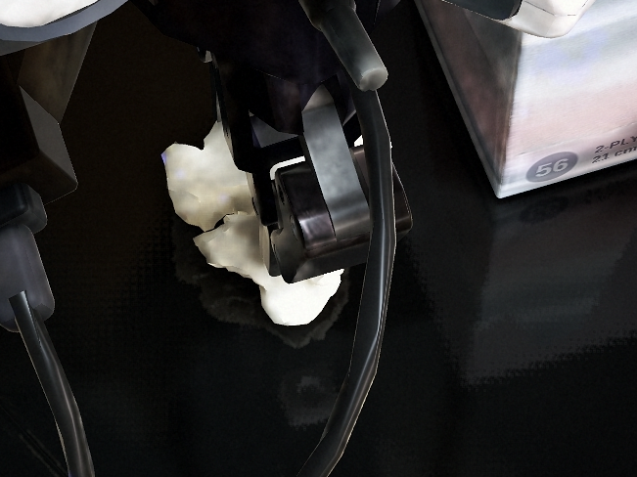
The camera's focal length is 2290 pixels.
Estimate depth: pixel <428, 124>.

68.1 cm

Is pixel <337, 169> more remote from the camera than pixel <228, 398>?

no

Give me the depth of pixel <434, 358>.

64.6 cm

